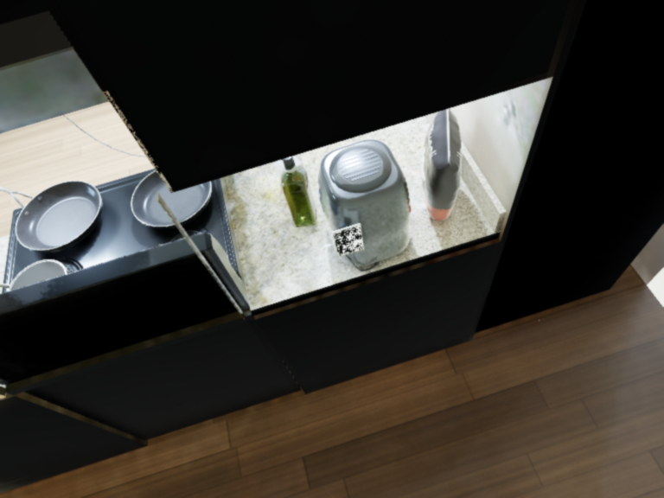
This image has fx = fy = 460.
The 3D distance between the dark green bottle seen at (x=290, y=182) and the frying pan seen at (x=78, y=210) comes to 0.8 m.
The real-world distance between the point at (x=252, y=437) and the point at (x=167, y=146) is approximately 1.6 m.
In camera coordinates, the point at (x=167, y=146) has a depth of 0.8 m.
